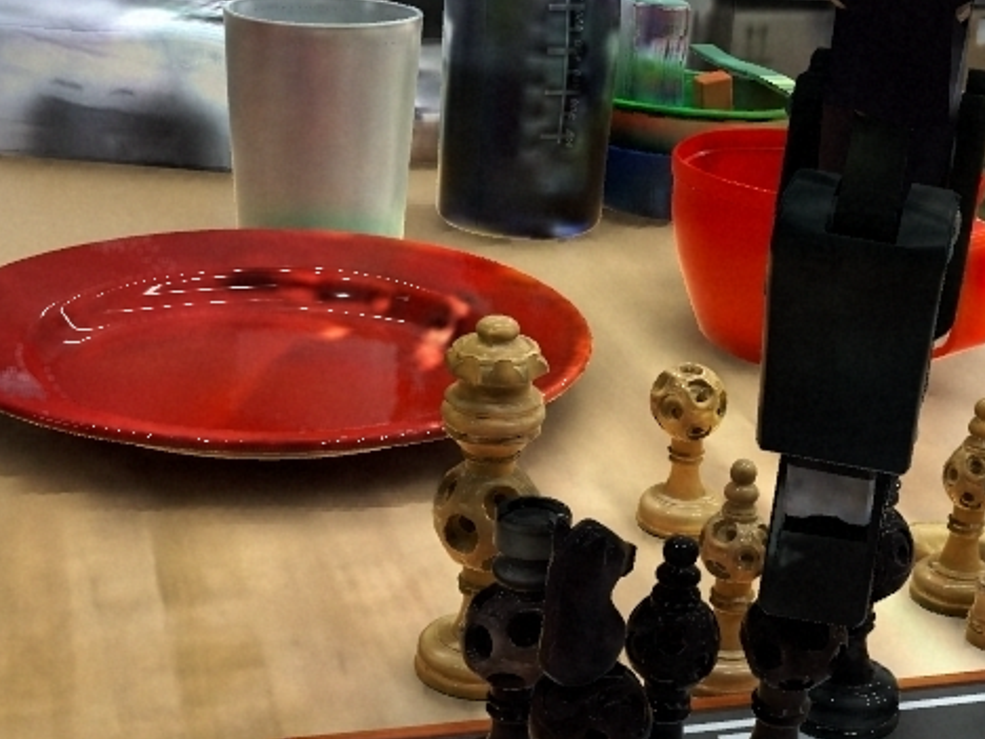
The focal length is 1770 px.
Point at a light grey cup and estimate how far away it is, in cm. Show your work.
Position in the image: (339, 64)
Endpoints: (227, 107), (414, 119)
Apparent size = √((414 − 227)² + (119 − 107)²) = 187 px
Physical size ≈ 9.0 cm
Distance = focal length × physical size / apparent size = 1770 × 9.0 / 187 = 85.2 cm
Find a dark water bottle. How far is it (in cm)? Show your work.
Position in the image: (533, 152)
Endpoints: (440, 104), (612, 111)
Apparent size = √((612 − 440)² + (111 − 104)²) = 172 px
Physical size ≈ 9.0 cm
Distance = focal length × physical size / apparent size = 1770 × 9.0 / 172 = 92.6 cm
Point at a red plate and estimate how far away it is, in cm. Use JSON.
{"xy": [249, 306], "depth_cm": 78.3}
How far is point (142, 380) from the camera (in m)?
0.690
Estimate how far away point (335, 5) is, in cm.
89.7
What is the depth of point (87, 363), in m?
0.706
